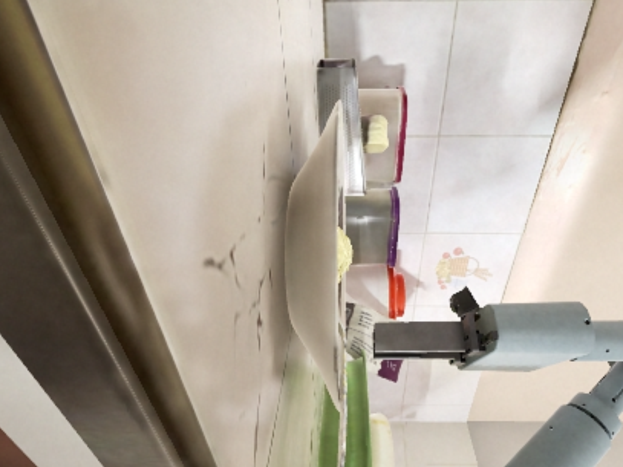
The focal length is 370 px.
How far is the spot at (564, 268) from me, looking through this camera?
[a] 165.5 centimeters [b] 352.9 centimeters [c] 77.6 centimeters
c
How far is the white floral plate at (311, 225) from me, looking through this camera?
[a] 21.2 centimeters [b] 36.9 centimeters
a
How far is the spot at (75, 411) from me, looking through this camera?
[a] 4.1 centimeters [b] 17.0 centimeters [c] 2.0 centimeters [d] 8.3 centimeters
d
